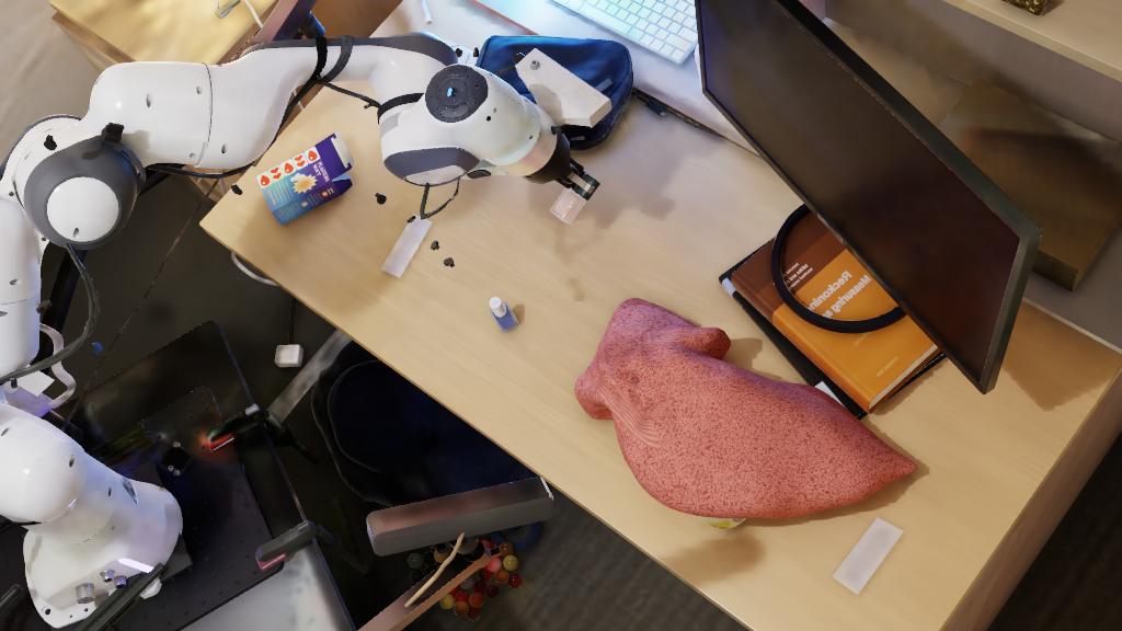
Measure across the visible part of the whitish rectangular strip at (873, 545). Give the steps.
True size ≈ 9.4 cm
Edge pixels: (844, 585), (890, 523)
Size in pixels = √((890 − 844)² + (585 − 523)²) = 77 px
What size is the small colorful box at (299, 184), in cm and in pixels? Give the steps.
True size ≈ 14.5 cm
Edge pixels: (267, 203), (351, 156)
Size in pixels = √((351 − 267)² + (203 − 156)²) = 96 px
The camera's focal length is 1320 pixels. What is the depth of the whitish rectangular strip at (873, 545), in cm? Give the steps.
Distance from the camera = focal length × true size / size in pixels = 1320 × 9.4 / 77 = 161.1 cm
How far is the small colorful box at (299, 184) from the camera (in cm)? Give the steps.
Distance from the camera = focal length × true size / size in pixels = 1320 × 14.5 / 96 = 199.4 cm
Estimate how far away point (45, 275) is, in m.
3.006
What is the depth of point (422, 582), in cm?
131.6
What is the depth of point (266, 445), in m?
1.787
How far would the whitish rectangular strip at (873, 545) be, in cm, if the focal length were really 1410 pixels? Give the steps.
Distance from the camera = focal length × true size / size in pixels = 1410 × 9.4 / 77 = 172.1 cm
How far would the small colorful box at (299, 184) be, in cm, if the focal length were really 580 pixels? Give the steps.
Distance from the camera = focal length × true size / size in pixels = 580 × 14.5 / 96 = 87.6 cm
